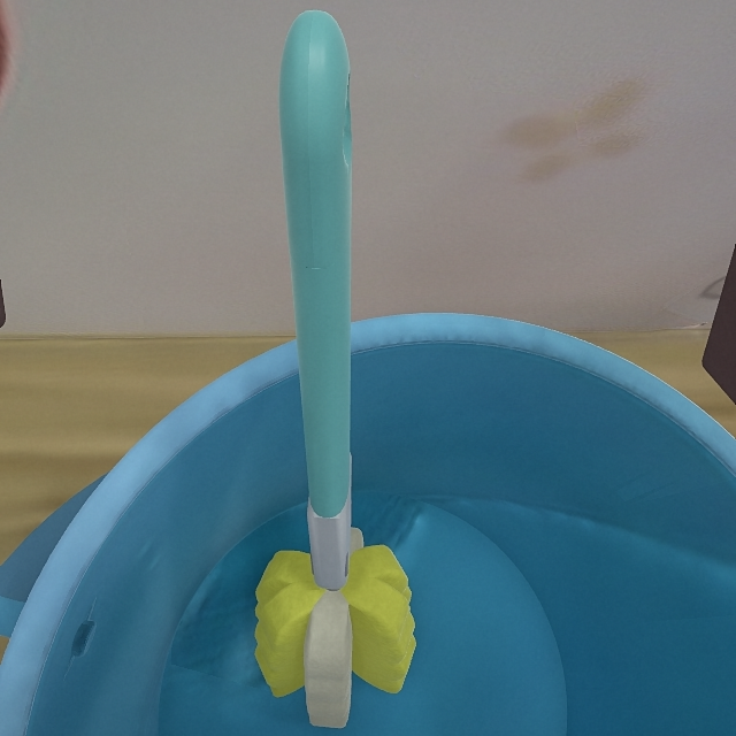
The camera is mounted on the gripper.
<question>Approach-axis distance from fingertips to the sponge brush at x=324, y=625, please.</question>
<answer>3.0 inches</answer>
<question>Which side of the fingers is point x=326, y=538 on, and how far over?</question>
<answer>left: 0.4 inches</answer>
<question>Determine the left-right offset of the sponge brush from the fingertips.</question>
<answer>left: 0.6 inches</answer>
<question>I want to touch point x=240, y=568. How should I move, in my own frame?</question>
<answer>left: 2.0 inches / down: 6.5 inches / forward: 5.1 inches</answer>
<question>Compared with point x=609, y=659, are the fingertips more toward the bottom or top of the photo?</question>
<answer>top</answer>
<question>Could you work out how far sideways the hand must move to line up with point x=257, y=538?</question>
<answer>left: 1.8 inches</answer>
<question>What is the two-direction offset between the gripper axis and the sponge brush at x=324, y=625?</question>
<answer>left: 0.6 inches / down: 5.5 inches</answer>
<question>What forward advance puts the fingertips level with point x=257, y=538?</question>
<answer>5.5 inches</answer>
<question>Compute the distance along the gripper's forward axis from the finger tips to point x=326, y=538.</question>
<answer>2.3 inches</answer>
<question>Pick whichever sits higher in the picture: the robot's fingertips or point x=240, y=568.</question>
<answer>the robot's fingertips</answer>
